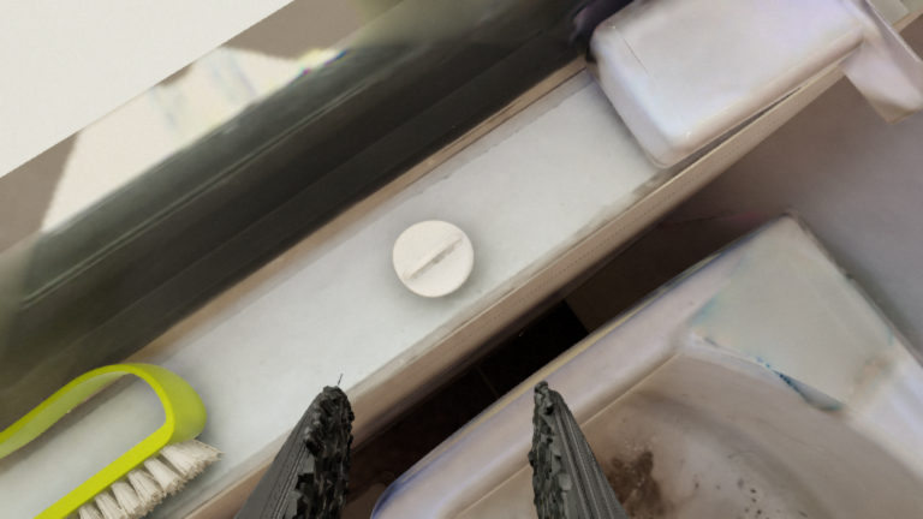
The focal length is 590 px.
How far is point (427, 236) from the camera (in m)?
0.195
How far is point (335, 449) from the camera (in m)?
0.108
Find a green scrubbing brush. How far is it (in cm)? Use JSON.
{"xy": [111, 488], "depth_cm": 17.8}
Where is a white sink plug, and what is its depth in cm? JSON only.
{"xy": [434, 258], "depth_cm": 19.0}
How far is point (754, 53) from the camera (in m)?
0.194
